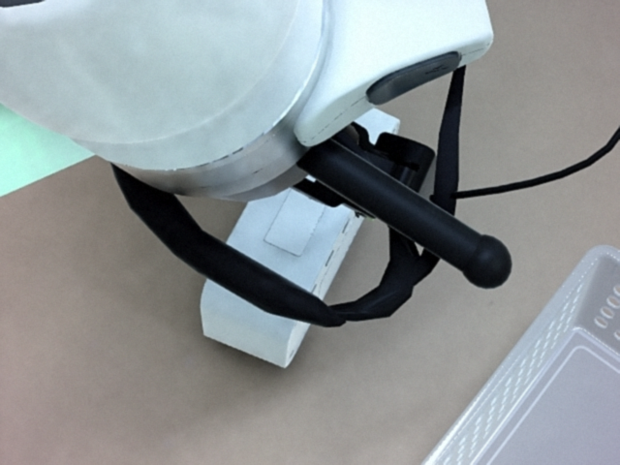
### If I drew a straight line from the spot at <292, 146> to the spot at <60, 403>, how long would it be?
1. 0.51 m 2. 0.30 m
2

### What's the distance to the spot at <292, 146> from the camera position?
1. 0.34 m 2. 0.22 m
1

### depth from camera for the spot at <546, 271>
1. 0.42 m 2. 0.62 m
2

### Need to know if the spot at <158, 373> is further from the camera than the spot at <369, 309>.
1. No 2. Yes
2

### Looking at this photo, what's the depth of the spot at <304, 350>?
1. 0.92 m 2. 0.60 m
2

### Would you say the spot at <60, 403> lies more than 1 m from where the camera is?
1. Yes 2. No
2

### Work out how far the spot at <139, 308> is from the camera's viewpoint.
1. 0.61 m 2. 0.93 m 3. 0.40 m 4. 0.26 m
1

